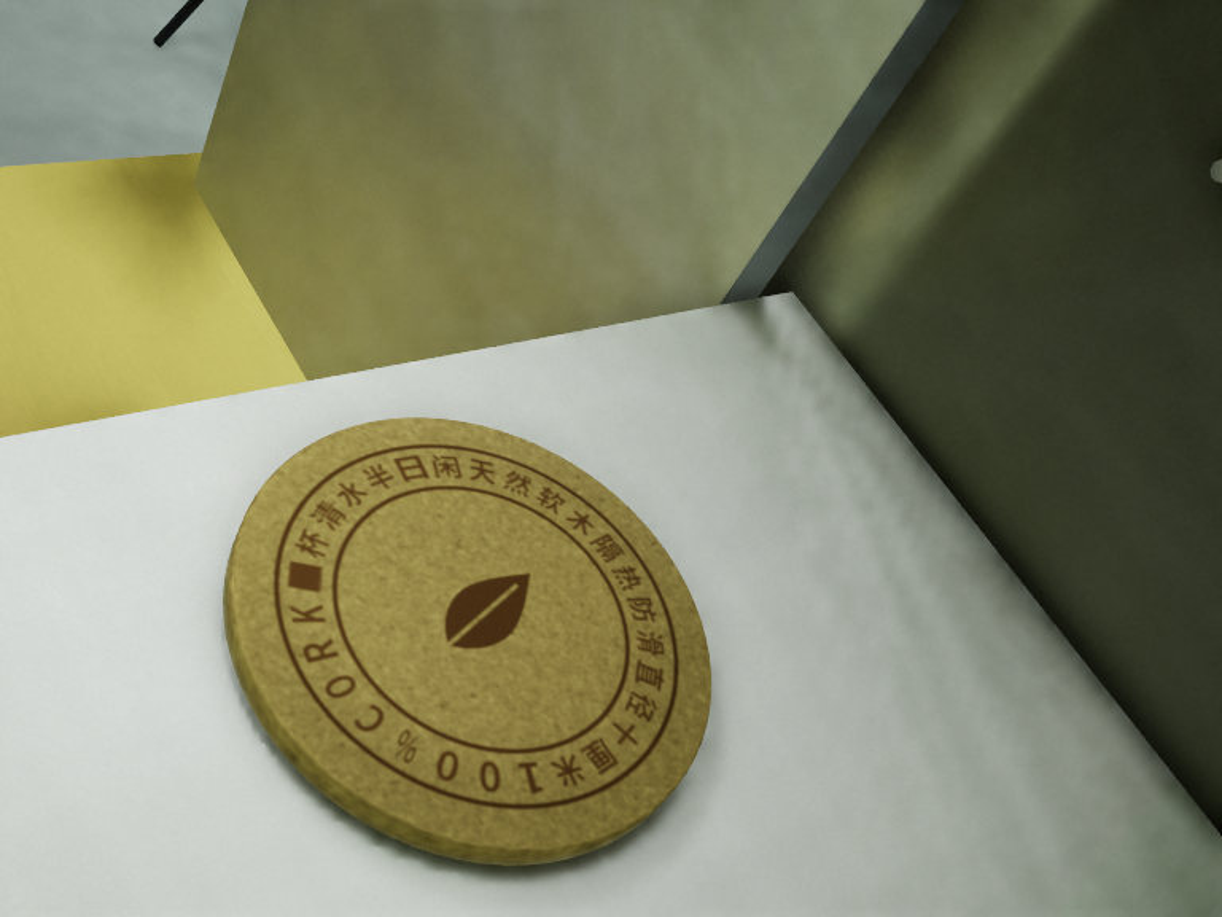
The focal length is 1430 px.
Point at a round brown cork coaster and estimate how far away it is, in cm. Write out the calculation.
Location: (474, 729)
Endpoints: (238, 528), (694, 756)
Span in the image = sqrt((694 - 238)^2 + (756 - 528)^2) = 510 px
Real span: about 9.8 cm
Depth = focal length * real span / span in the image = 1430 * 9.8 / 510 = 27.5 cm
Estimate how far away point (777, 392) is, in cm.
37.5
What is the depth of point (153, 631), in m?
0.253
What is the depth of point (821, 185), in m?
0.369
